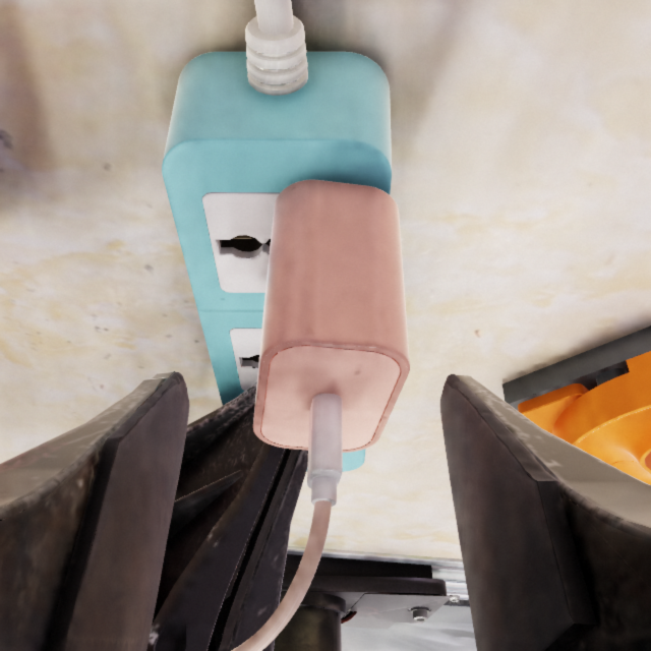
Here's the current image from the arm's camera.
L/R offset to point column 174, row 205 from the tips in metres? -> 0.031 m to the left
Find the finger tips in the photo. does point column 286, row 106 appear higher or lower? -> higher
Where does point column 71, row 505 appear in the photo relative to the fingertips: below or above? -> below
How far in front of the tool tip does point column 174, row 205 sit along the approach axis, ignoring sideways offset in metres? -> 0.030 m
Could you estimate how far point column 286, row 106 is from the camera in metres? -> 0.139 m
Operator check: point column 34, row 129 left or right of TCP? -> left
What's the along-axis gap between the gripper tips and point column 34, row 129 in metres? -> 0.062 m
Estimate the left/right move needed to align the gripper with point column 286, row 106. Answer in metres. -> 0.006 m to the left
